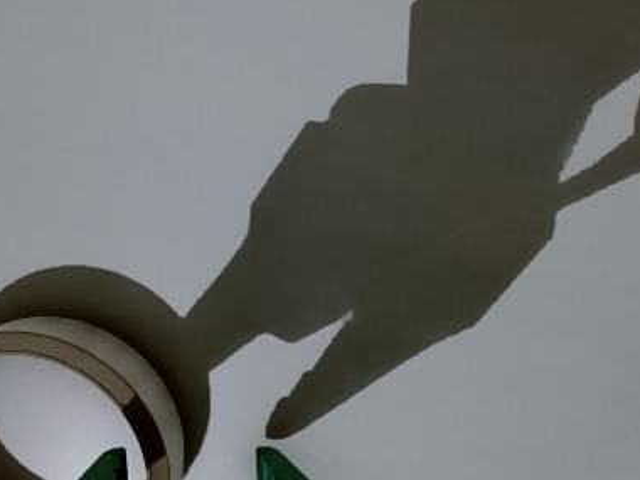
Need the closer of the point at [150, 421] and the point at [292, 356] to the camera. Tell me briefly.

It looks like the point at [150, 421] is nearer.

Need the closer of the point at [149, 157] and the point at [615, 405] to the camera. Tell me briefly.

It looks like the point at [149, 157] is nearer.

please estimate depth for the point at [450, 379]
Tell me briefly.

Maybe 142 millimeters.

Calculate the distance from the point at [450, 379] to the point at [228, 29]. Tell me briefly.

128 millimeters or so.

